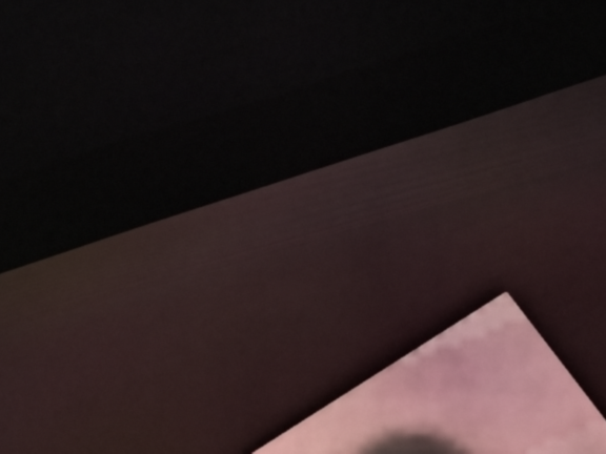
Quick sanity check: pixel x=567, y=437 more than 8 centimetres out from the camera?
yes

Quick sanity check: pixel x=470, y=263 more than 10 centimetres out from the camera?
yes

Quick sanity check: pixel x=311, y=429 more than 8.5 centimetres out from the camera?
yes

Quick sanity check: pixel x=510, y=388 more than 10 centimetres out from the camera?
yes

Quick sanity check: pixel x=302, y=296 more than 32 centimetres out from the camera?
no

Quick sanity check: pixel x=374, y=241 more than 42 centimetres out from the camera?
no

